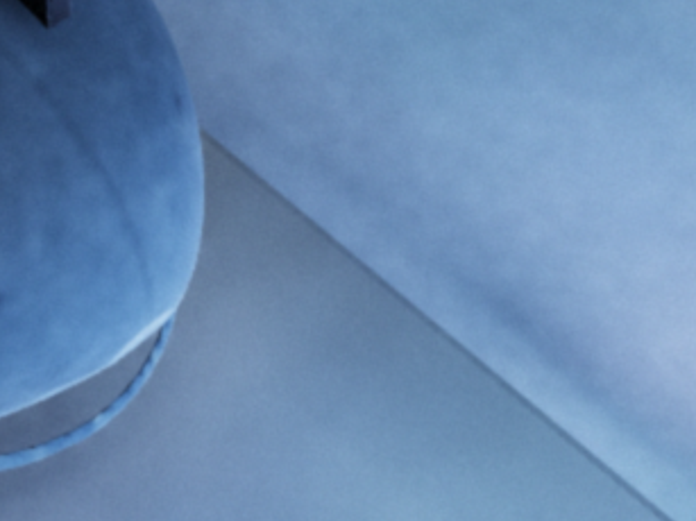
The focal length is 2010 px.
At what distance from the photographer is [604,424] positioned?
0.47m

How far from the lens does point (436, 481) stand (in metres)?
0.46

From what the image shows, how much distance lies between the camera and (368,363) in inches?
18.12

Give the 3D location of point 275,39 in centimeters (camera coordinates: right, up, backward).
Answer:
(-1.6, 4.8, -43.5)

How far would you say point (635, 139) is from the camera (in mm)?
406

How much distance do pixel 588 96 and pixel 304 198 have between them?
8.7 cm

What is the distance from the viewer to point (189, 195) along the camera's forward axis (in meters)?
0.32

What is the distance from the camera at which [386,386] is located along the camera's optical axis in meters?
0.46

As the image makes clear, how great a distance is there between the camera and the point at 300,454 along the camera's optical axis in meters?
0.44

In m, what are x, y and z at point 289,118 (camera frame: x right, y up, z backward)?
(-0.013, 0.032, -0.450)

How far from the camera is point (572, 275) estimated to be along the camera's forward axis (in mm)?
441

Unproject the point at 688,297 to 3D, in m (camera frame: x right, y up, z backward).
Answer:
(0.072, -0.008, -0.429)

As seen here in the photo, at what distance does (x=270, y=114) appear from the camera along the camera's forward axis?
17.81 inches
